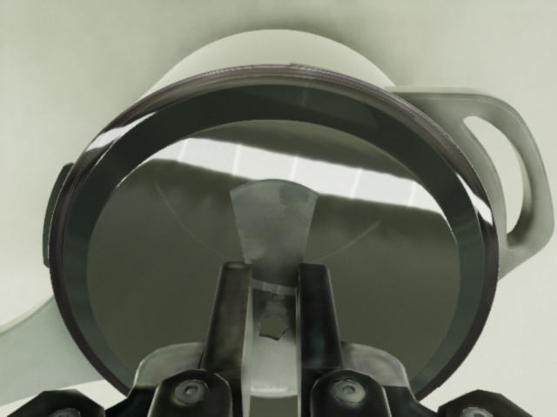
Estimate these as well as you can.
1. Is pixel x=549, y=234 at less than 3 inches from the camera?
nope
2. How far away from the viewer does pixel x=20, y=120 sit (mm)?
219 millimeters
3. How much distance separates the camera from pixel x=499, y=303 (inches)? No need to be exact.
10 inches
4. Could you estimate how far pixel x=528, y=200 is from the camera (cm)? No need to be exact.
15 centimeters
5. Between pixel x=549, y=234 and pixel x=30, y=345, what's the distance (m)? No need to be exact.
0.15 meters
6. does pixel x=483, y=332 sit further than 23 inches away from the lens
nope
